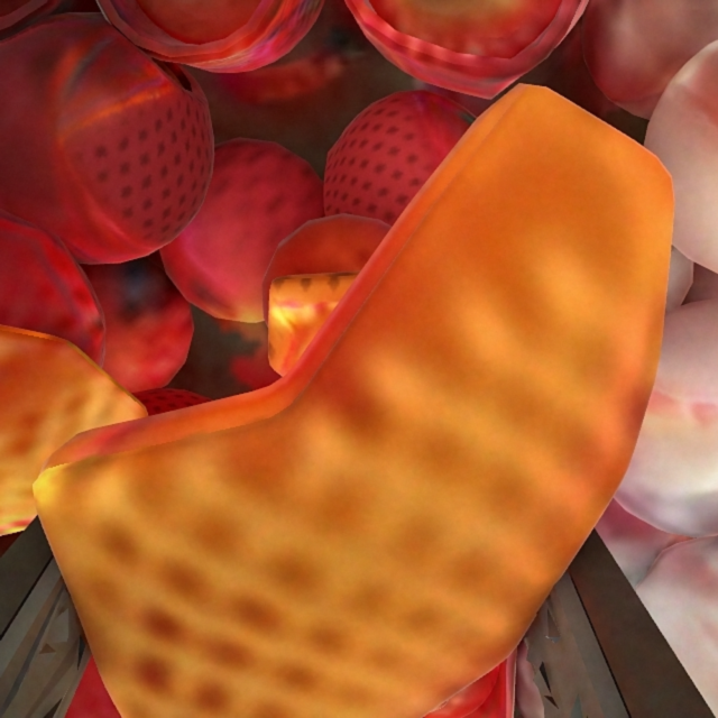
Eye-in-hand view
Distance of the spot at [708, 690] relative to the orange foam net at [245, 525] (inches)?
About 9.7 in.

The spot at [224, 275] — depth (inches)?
Looks like 9.8 in.

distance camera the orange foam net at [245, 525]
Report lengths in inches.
2.4 in from the camera.

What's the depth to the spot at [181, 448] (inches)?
That's 2.4 in.

